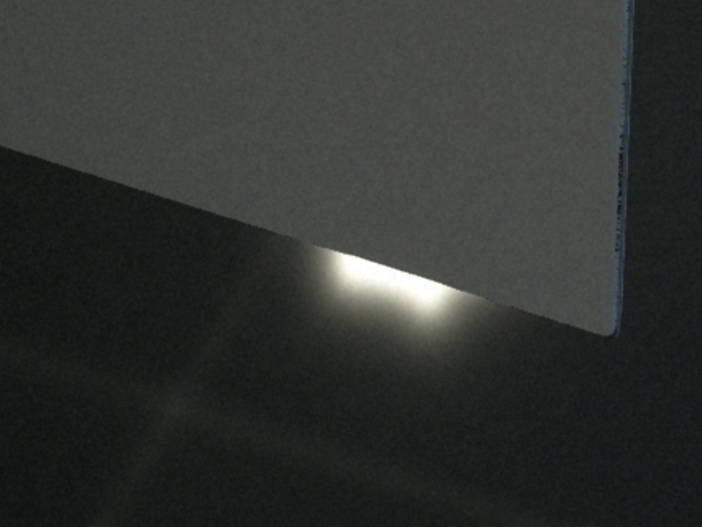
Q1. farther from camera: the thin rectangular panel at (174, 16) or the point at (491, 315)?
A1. point at (491, 315)

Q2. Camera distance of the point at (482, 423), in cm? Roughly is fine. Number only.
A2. 86

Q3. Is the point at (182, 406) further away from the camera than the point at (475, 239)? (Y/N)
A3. Y

